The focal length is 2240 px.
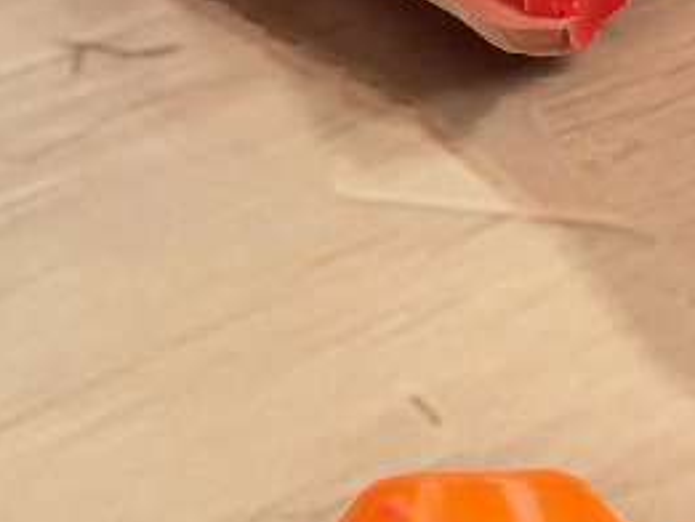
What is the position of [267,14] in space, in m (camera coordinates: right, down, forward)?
(-0.009, -0.028, 0.250)

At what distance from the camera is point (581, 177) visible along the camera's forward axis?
0.234 m

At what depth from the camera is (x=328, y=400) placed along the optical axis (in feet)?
0.723

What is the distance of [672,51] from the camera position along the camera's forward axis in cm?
24.2

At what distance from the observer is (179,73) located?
0.808ft

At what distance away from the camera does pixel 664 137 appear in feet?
0.774

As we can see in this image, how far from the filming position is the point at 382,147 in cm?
23.8

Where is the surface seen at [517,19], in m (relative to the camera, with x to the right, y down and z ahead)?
(0.017, -0.024, 0.221)

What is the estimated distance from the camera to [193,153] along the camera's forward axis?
0.240 m

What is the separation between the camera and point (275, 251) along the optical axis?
0.231 metres

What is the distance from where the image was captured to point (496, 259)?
229 mm
